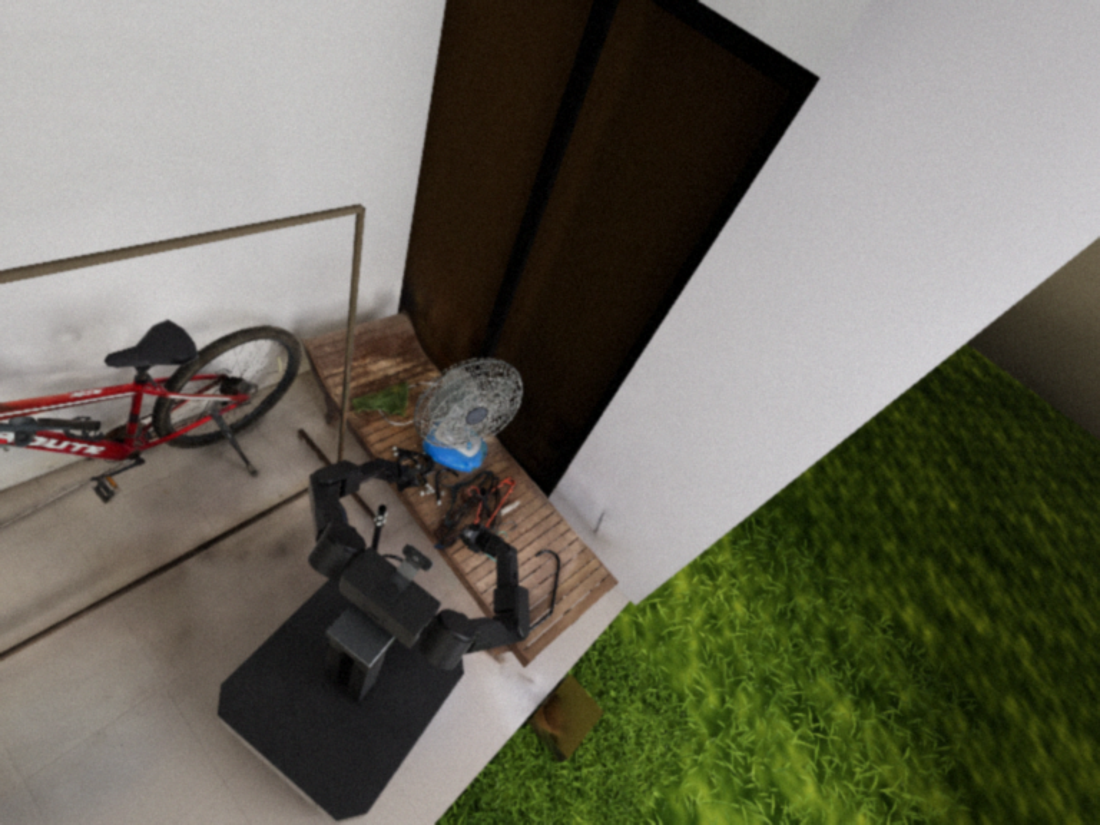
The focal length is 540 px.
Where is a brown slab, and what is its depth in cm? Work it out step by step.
Position in the image: (575, 721)
Endpoints: (544, 700), (585, 736)
Size in pixels = √((585 - 544)² + (736 - 700)²) = 55 px
True size ≈ 21.3 cm
Depth = focal length × true size / size in pixels = 540 × 21.3 / 55 = 209.1 cm
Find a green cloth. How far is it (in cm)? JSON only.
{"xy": [400, 393], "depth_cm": 251.2}
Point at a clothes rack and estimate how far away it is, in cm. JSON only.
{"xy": [36, 272], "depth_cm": 102.0}
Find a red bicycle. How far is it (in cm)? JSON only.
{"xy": [161, 347], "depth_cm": 171.9}
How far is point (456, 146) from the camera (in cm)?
221.1
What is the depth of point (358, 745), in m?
1.724
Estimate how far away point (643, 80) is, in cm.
159.9
